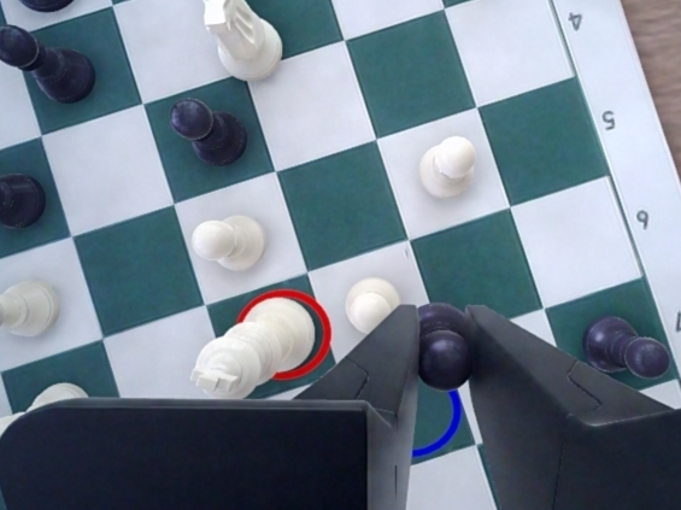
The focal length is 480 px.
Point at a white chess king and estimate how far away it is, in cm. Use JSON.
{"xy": [230, 370], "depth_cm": 11.4}
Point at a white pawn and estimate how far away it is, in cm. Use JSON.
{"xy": [6, 312], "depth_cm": 15.7}
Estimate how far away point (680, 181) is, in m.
0.178
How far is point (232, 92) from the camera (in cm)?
17.6
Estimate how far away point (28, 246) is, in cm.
17.3
